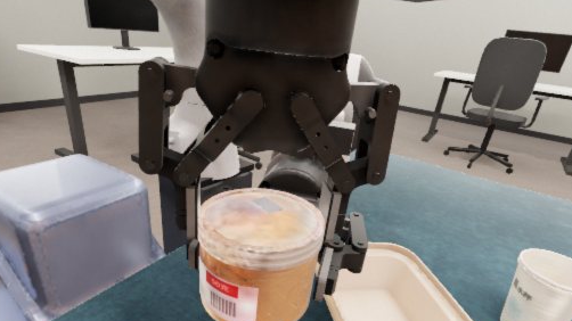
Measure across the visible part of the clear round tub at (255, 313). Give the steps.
Real size ≈ 7.4 cm
Opposite edges: (199, 286), (310, 295)
Size in the image = √((310 - 199)² + (295 - 286)²) = 111 px
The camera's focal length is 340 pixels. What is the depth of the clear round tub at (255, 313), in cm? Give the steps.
Depth = focal length · real size / size in the image = 340 · 7.4 / 111 = 22.7 cm
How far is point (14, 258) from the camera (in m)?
0.508
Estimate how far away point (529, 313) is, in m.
0.367
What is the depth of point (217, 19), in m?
0.152
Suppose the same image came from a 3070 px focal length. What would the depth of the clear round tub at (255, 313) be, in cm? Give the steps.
Depth = focal length · real size / size in the image = 3070 · 7.4 / 111 = 204.7 cm
